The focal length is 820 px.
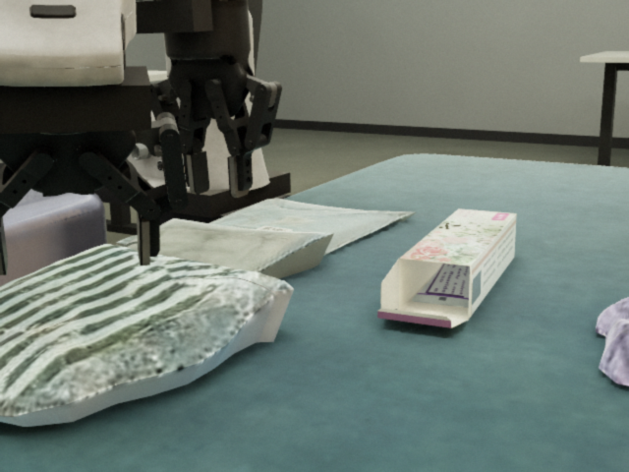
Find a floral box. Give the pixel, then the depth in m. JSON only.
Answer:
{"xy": [468, 246], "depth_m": 0.675}

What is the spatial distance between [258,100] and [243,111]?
4.3 cm

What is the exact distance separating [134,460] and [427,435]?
162mm

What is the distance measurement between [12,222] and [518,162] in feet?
2.571

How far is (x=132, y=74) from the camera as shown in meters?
0.424

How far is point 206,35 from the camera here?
687 millimetres

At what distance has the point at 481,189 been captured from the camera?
1.113 meters

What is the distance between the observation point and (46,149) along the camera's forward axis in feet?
1.598

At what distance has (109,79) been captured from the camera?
1.309ft

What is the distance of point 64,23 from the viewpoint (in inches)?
15.63

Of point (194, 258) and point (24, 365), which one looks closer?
point (24, 365)

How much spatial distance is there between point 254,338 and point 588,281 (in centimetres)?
31.6

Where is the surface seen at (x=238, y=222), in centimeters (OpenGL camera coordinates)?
(-8.4, 1.5, -90.0)

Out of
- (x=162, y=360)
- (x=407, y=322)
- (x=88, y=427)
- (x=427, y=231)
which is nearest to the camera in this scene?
(x=88, y=427)

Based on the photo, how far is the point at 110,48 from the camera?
15.48 inches

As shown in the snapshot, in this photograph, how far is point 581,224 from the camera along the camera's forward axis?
919 millimetres

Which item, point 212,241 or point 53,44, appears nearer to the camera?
point 53,44

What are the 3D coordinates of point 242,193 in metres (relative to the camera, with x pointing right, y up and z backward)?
(-0.066, 0.039, -0.747)
